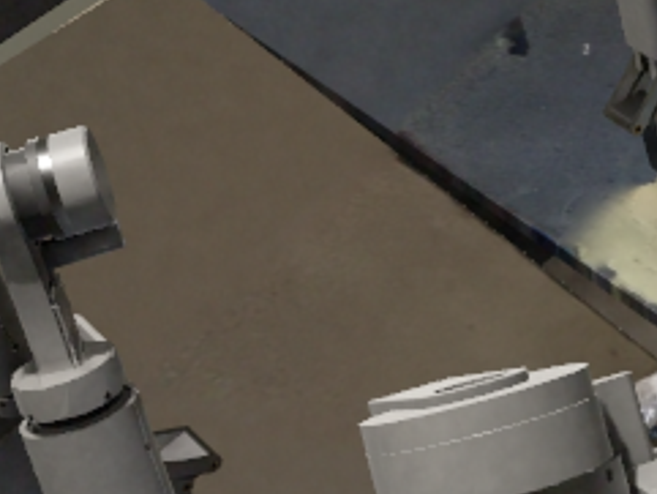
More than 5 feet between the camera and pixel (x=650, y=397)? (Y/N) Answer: N.
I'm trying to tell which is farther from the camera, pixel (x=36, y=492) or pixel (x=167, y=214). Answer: pixel (x=167, y=214)
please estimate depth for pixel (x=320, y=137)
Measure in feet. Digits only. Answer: 4.3
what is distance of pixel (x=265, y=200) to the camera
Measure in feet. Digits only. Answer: 4.2
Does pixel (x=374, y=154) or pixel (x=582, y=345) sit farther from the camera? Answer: pixel (x=374, y=154)
